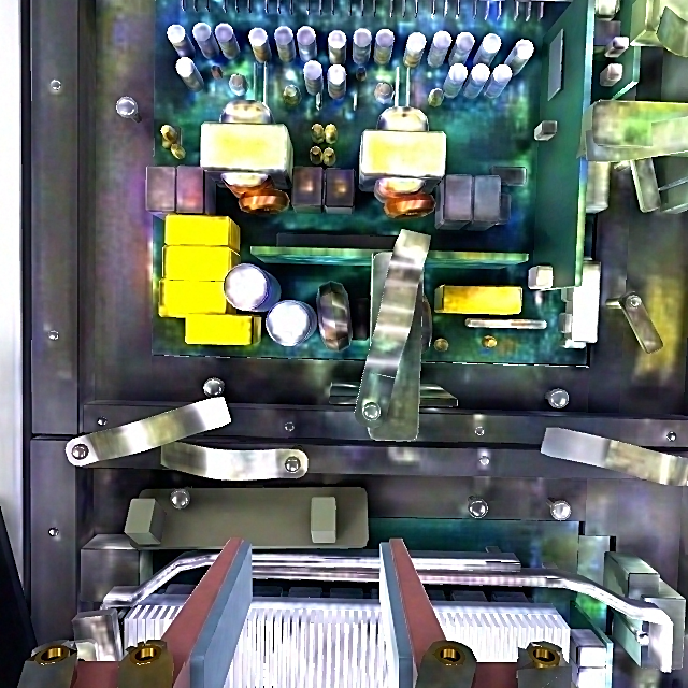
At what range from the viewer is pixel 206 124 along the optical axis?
8.36 inches

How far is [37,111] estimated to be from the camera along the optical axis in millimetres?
224

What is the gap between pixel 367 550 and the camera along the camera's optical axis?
237 millimetres

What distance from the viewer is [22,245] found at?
22.7cm

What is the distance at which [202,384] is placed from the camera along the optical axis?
24.5 centimetres

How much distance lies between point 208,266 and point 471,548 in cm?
17.5

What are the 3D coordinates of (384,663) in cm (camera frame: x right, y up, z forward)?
(1.7, -13.2, 21.8)

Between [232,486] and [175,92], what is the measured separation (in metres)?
0.181

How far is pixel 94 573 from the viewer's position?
23.1 cm

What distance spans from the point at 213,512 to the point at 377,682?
0.318 ft

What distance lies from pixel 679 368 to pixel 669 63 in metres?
0.136

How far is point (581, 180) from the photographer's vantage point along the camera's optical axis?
0.201 meters

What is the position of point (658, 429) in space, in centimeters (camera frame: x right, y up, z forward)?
(13.9, -3.8, 23.5)

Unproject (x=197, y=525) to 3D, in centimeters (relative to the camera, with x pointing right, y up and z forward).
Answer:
(-6.4, -7.9, 23.2)

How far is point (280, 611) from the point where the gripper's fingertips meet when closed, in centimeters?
5.7

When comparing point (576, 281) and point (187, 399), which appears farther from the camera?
point (187, 399)

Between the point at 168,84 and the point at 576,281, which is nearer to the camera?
the point at 576,281

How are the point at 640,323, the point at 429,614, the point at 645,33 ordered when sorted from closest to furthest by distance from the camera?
the point at 429,614
the point at 645,33
the point at 640,323

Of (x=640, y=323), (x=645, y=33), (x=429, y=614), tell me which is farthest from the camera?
(x=640, y=323)

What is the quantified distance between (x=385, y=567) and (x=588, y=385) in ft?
0.473

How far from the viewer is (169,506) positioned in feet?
0.775

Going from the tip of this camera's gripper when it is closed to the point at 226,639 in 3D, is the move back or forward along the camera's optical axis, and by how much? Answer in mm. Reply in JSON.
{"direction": "back", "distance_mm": 39}

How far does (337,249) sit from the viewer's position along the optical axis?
0.206 m

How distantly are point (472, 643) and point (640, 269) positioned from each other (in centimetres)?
17.8

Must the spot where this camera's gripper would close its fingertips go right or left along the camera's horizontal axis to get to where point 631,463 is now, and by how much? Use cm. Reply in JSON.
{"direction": "right", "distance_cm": 12.2}

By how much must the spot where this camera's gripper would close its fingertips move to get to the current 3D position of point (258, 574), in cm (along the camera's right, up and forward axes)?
(-2.8, -2.6, 5.6)

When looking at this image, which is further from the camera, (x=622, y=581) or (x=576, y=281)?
(x=622, y=581)
